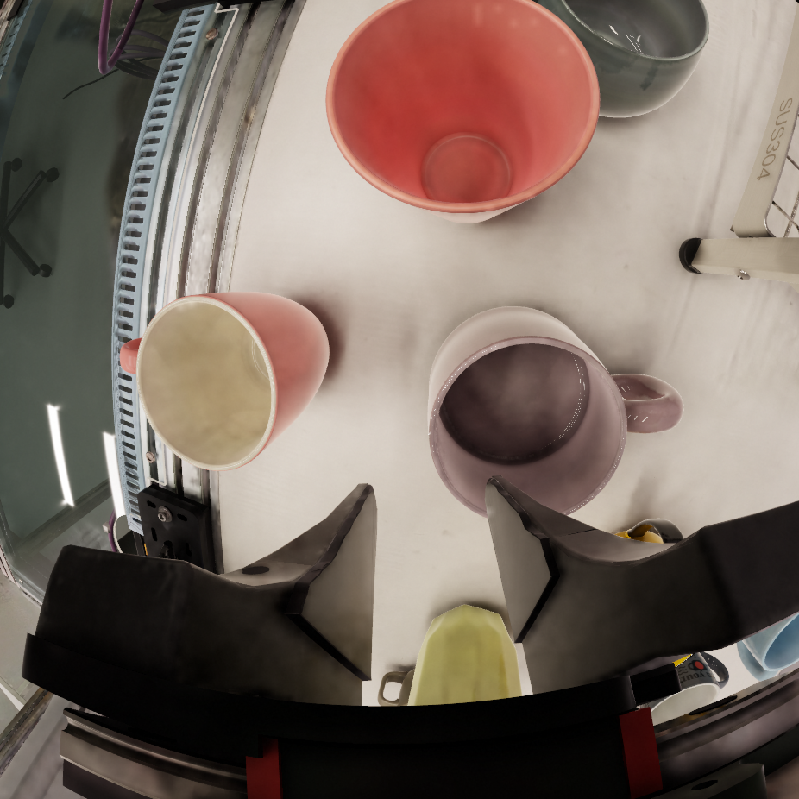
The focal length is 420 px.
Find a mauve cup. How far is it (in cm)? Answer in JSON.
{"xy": [492, 396], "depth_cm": 25.7}
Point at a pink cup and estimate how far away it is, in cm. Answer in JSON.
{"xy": [234, 355], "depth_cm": 24.7}
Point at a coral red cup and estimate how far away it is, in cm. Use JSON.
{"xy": [490, 103], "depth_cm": 17.2}
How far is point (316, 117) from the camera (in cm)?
21.9
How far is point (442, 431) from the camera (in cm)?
23.7
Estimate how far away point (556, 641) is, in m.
0.080
